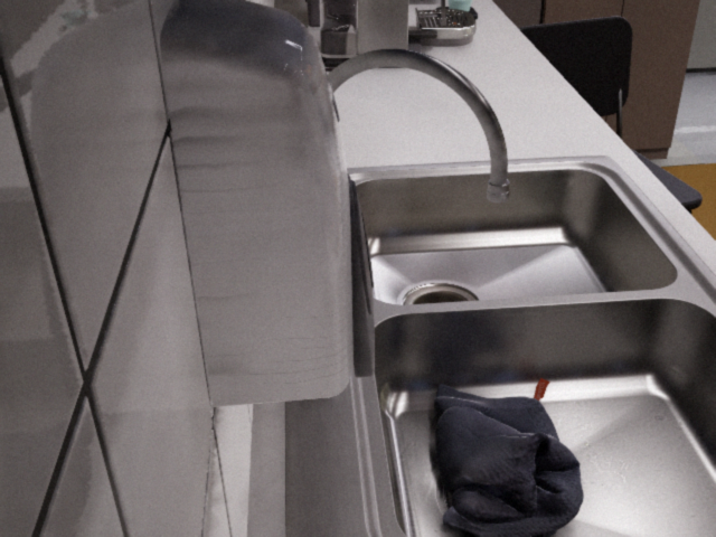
quick q: pixel (x=316, y=22) under 10 ft from the cam? Answer yes or no.
Yes
distance from camera to the dark cloth at (x=503, y=459)? Measure in feet. No need to be exact.
3 ft
Which sits further from the lens, the faucet spout at (x=436, y=69) or pixel (x=658, y=326)?
Pixel (x=658, y=326)
How far does the camera sit from pixel (x=342, y=111)? Measure in feet. No need to be exact.
5 ft
Checking: how far is pixel (x=584, y=285) from my camera right now? Measure in feet. No need to be exact.
4 ft
Compute the norm of the vector from pixel (x=658, y=326) to pixel (x=326, y=257). Measure in feet. No need to be exact.
2 ft
